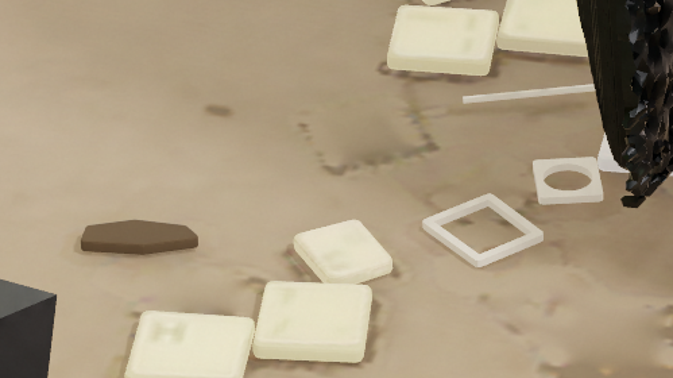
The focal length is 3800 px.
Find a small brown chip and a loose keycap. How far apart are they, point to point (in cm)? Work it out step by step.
Small brown chip: at (105, 235), depth ≈ 51.1 cm
Loose keycap: at (441, 46), depth ≈ 55.0 cm
Gap across the image ≈ 5.3 cm
Depth gap = 55.0 − 51.1 = 3.9 cm
Total distance = √(gap across the image² + depth gap²) = √(5.3² + 3.9²) = 6.6 cm
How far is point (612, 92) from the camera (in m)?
0.480
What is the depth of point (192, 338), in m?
0.490
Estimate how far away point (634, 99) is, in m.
0.478
